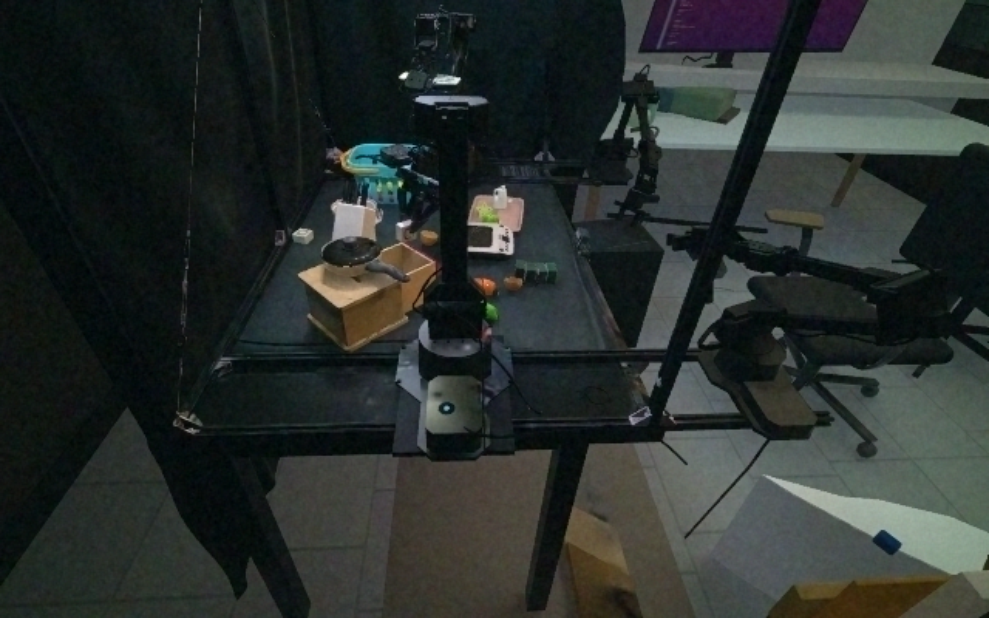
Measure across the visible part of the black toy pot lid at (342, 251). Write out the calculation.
True size: about 11.3 cm
Edge pixels: (321, 251), (381, 251)
Apparent size = 381 - 321 = 60 px
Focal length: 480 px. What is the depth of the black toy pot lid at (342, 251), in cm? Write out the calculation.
Depth = focal length * true size / apparent size = 480 * 11.3 / 60 = 90.4 cm
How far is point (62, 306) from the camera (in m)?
1.465
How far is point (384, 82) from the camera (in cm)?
157.3
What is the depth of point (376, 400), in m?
0.824
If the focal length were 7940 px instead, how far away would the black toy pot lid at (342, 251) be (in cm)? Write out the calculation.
Depth = focal length * true size / apparent size = 7940 * 11.3 / 60 = 1495.4 cm
